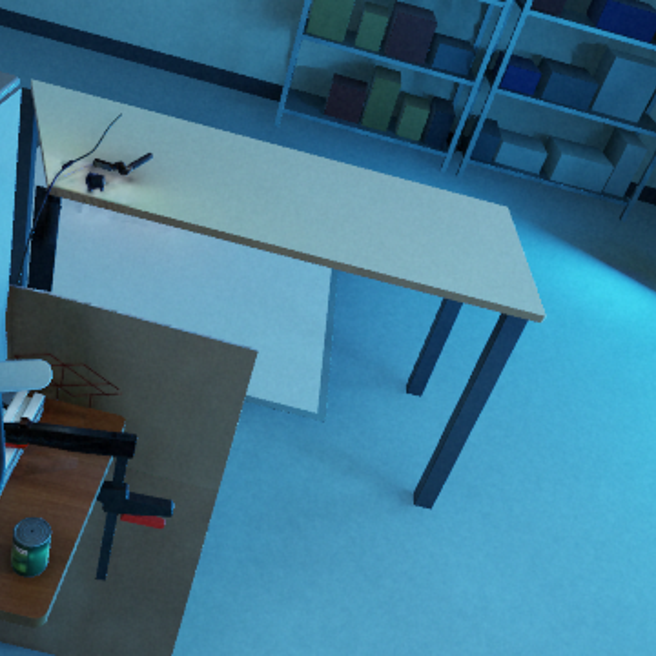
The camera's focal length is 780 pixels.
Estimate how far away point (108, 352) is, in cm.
119.5
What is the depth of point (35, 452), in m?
1.11
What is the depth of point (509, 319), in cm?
189.5
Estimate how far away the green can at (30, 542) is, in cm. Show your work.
True size ≈ 7.2 cm
Edge pixels: (28, 577), (33, 517)
Size in pixels = sqrt((33 - 28)^2 + (577 - 517)^2) = 60 px
Distance from the camera = focal length * true size / size in pixels = 780 * 7.2 / 60 = 93.6 cm
